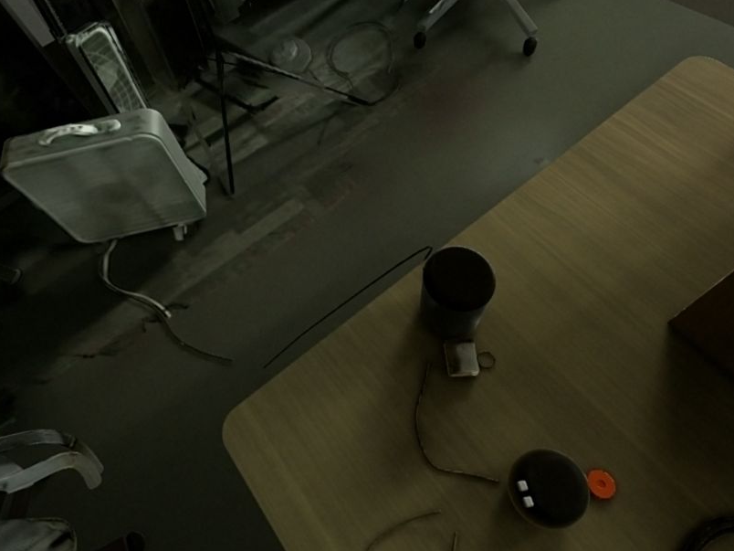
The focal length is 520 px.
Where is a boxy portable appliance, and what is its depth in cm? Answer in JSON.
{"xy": [68, 180], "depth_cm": 164.1}
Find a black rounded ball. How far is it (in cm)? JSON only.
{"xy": [562, 488], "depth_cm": 65.5}
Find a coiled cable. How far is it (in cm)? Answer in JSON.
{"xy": [702, 542], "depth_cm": 67.7}
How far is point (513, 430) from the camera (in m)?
0.787
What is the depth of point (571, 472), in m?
0.662
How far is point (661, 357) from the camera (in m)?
0.804
